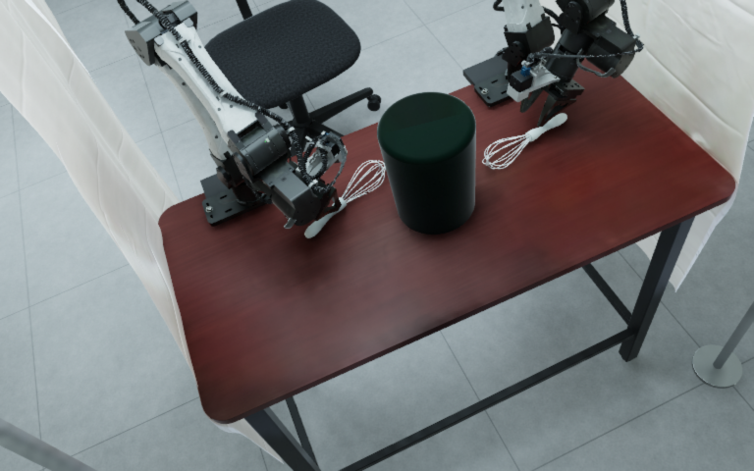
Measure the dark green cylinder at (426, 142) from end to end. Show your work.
Physical size ~ 25.4 cm
Opposite edges: (426, 92), (426, 234)
Apparent size = 234 - 92 = 142 px
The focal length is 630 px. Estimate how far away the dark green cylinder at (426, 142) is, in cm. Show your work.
Distance from the camera = focal length * physical size / apparent size = 630 * 25.4 / 142 = 112.7 cm
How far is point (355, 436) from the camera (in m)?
1.716
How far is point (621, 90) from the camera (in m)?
1.293
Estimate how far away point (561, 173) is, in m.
1.194
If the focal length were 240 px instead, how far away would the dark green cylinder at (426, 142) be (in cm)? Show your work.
Distance from the camera = focal length * physical size / apparent size = 240 * 25.4 / 142 = 42.9 cm
